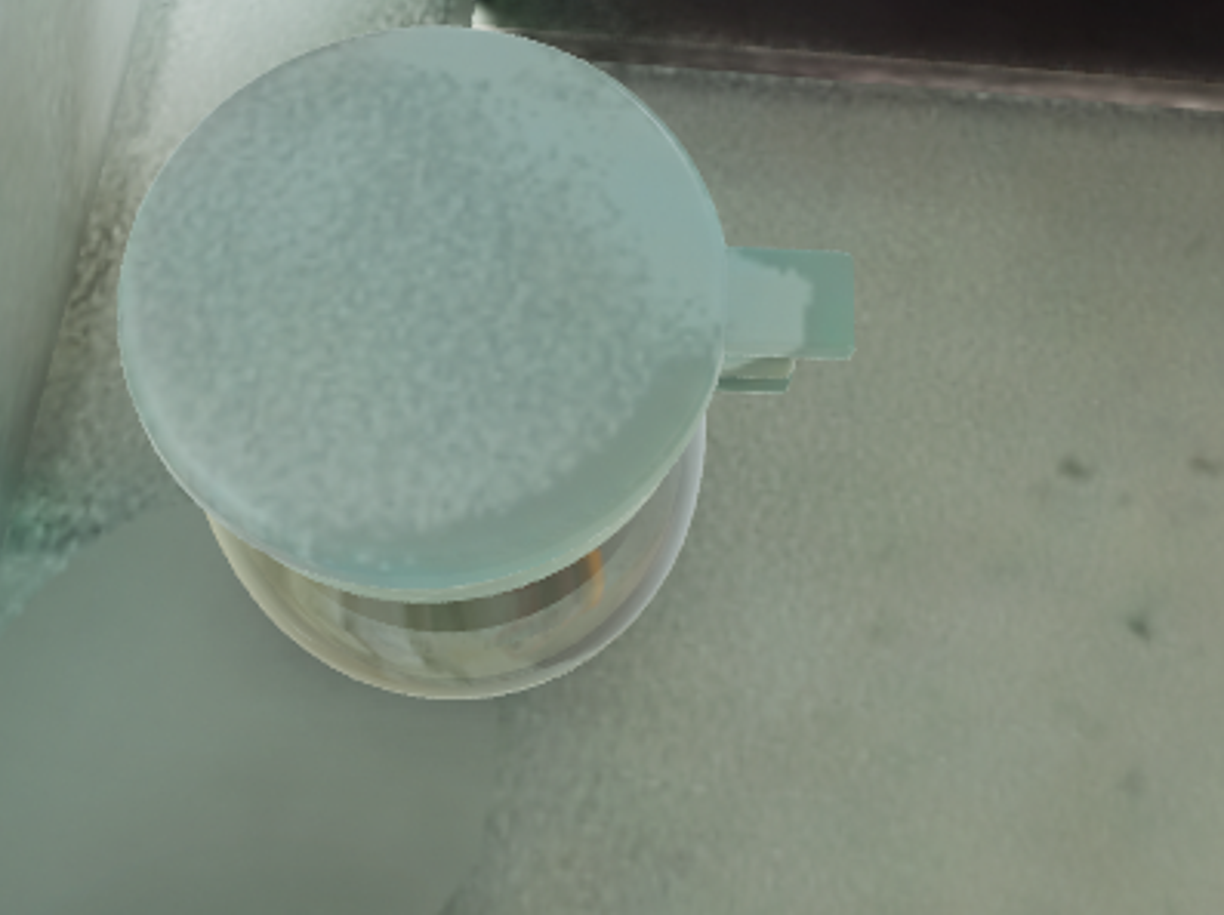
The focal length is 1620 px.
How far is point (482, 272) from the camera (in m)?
0.224
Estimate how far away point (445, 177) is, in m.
0.231
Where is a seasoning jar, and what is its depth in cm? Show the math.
Location: (430, 235)
Endpoints: (188, 135), (684, 538)
Apparent size = sqrt((684 - 188)**2 + (538 - 135)**2) = 639 px
Physical size ~ 9.7 cm
Depth = focal length * physical size / apparent size = 1620 * 9.7 / 639 = 24.6 cm
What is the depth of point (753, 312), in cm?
22.2
